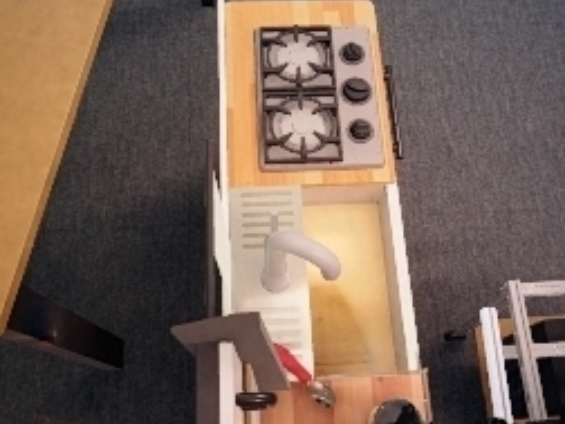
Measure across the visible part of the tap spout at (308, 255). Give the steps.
Actual span ≈ 9.3 cm
Edge pixels: (267, 250), (338, 259)
Apparent span = √((338 − 267)² + (259 − 250)²) = 72 px
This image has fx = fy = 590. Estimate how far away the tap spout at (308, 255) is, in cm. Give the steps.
Distance from the camera = focal length × actual span ÷ apparent span = 590 × 9.3 ÷ 72 = 76.2 cm
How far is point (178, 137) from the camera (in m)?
1.595
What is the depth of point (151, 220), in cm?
150.9
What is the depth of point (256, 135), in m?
1.019
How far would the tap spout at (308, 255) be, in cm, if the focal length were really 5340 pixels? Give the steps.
Distance from the camera = focal length × actual span ÷ apparent span = 5340 × 9.3 ÷ 72 = 689.8 cm
